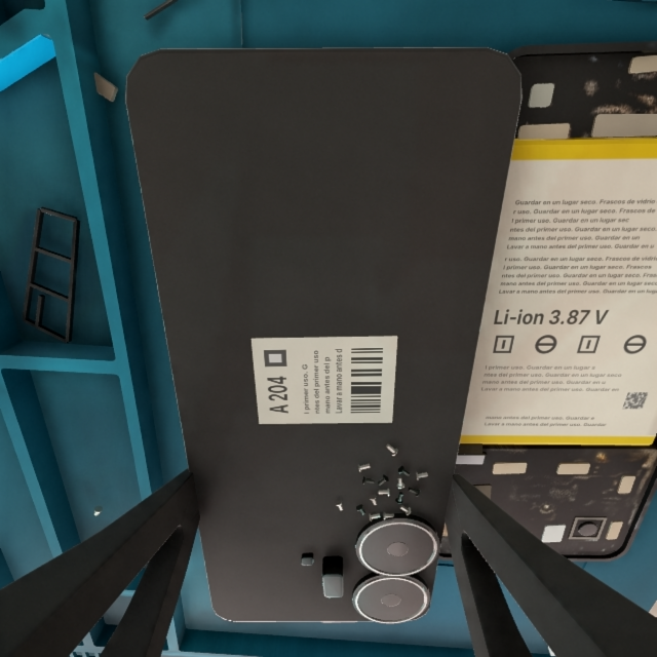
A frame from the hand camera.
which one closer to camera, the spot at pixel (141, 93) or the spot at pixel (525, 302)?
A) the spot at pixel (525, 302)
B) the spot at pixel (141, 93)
B)
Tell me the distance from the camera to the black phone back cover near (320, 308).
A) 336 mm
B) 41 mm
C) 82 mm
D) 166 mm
C)
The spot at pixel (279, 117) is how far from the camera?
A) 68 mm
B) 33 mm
A)
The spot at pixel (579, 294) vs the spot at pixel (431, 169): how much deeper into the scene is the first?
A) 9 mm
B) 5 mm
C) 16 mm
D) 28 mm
D)
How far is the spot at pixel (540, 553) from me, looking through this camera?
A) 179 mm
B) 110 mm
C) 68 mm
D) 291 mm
C)
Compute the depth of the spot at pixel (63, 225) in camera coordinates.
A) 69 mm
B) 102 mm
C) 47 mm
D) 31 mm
B)
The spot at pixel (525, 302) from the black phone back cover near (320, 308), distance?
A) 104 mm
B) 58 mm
B)
